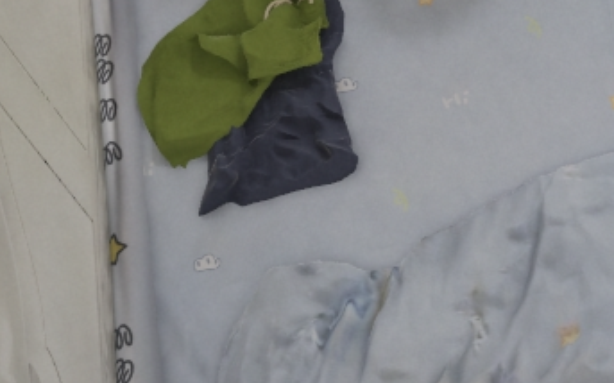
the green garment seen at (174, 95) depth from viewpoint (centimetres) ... 461
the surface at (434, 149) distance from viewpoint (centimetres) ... 441
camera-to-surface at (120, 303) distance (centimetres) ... 444
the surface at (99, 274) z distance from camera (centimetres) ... 445
